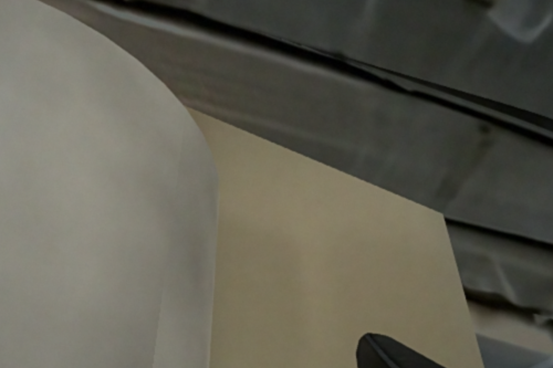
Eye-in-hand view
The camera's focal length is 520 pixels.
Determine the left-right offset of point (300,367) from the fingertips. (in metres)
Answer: 0.018 m to the right or so.
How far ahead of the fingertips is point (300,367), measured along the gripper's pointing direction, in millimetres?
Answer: I'd say 39 mm.
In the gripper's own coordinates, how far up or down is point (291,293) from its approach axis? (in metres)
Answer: Go 0.015 m down.
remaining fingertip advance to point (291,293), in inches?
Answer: Around 2.2 in to go.
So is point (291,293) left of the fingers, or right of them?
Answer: Right, that's it.
